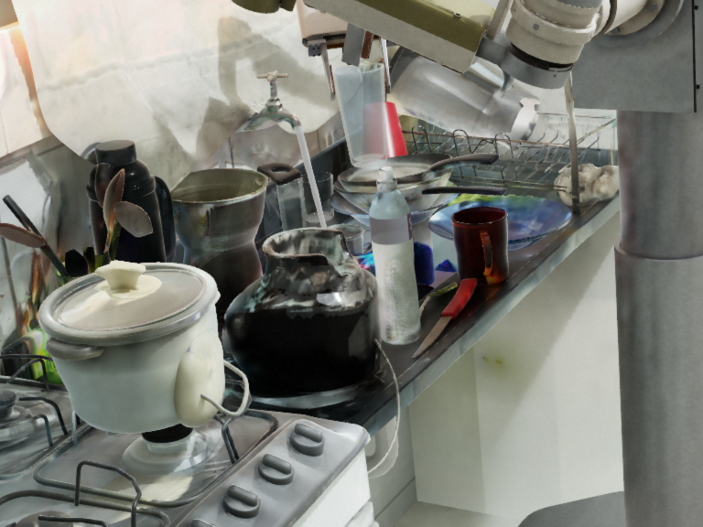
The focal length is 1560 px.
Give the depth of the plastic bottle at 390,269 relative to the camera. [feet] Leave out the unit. 7.4
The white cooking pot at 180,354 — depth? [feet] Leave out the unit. 5.7
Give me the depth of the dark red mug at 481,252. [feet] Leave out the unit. 8.1
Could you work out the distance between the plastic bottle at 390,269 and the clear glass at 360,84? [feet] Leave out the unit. 0.9
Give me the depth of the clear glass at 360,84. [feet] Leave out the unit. 7.5
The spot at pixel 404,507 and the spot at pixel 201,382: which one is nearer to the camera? spot at pixel 201,382
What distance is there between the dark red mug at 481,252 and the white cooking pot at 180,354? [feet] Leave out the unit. 2.7
